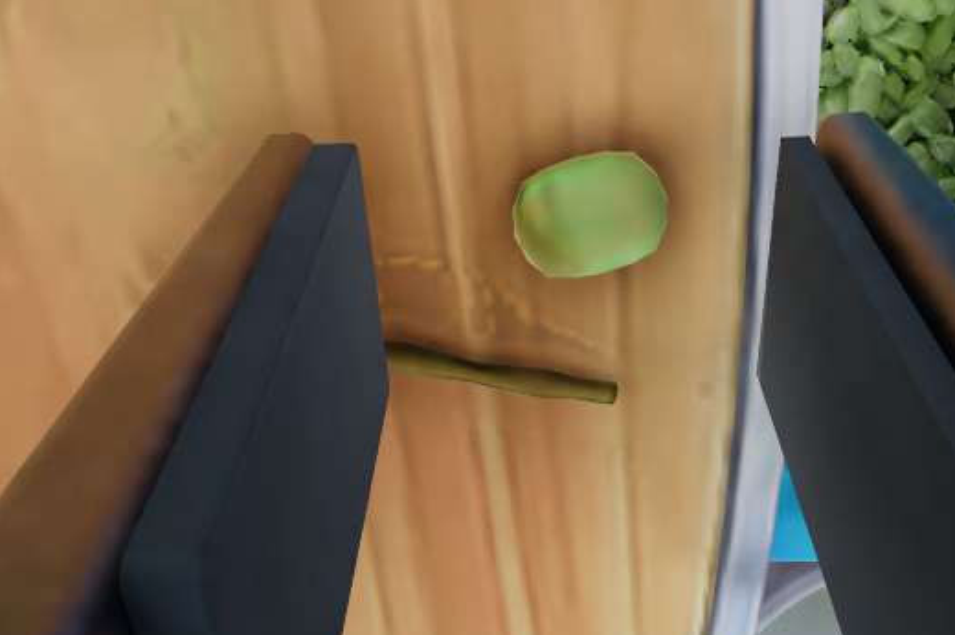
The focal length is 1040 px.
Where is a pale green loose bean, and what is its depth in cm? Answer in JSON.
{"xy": [584, 191], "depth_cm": 8.8}
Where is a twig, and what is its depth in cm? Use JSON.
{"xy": [531, 380], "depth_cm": 10.2}
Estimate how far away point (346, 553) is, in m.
0.065
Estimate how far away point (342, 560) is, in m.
0.064
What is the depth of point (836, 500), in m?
0.061
